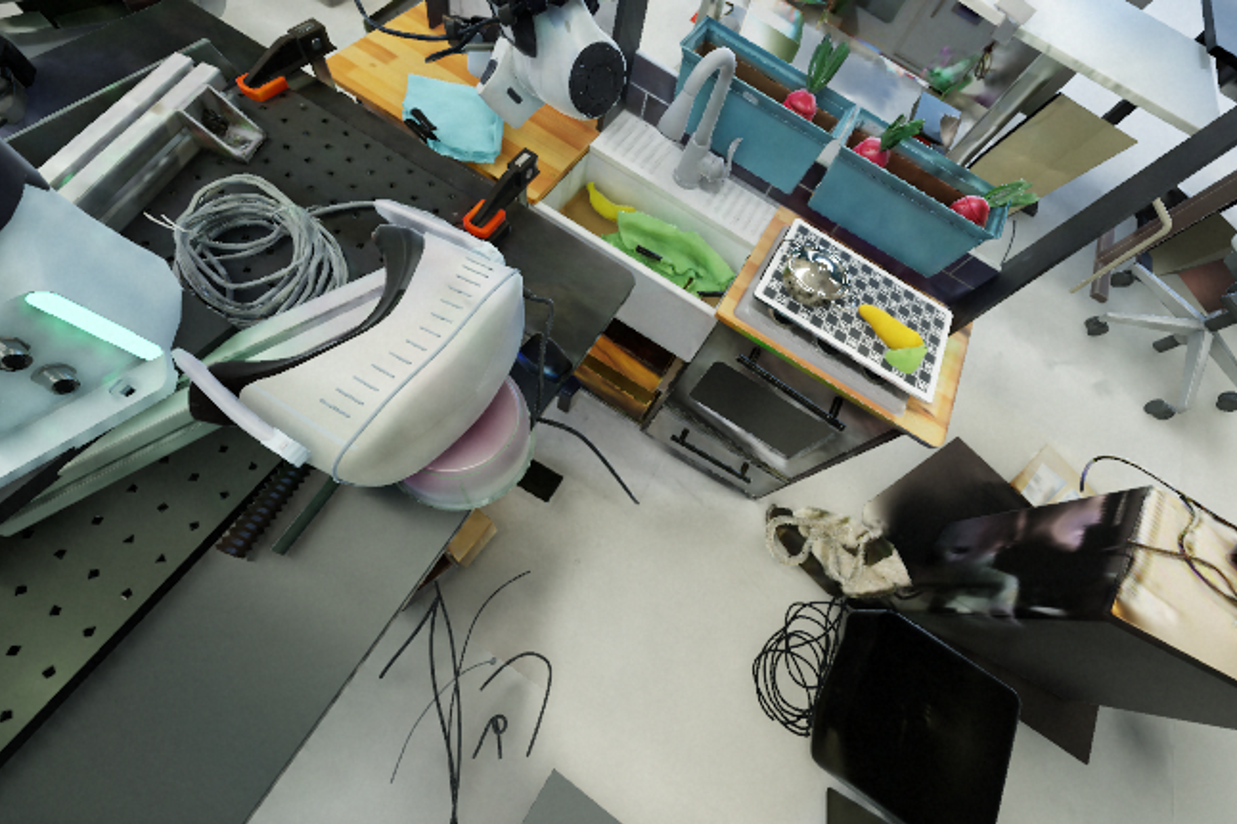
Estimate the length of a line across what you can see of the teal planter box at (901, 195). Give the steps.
Actual size ≈ 24.4 cm
Edges: (835, 156), (980, 243)
Apparent size = √((980 − 835)² + (243 − 156)²) = 169 px
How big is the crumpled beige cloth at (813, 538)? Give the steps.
Actual size ≈ 37.8 cm
Edges: (767, 509), (895, 591)
Apparent size = √((895 − 767)² + (591 − 509)²) = 152 px
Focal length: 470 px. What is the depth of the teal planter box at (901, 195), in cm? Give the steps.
Depth = focal length × actual size / apparent size = 470 × 24.4 / 169 = 67.9 cm
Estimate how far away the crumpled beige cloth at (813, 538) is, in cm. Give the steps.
Depth = focal length × actual size / apparent size = 470 × 37.8 / 152 = 116.9 cm
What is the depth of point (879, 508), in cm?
129.2
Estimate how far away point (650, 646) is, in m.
1.043
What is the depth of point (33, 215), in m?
0.247
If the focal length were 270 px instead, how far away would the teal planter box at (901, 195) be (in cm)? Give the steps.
Depth = focal length × actual size / apparent size = 270 × 24.4 / 169 = 39.0 cm
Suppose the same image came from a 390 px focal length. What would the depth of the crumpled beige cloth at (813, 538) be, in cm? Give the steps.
Depth = focal length × actual size / apparent size = 390 × 37.8 / 152 = 97.0 cm
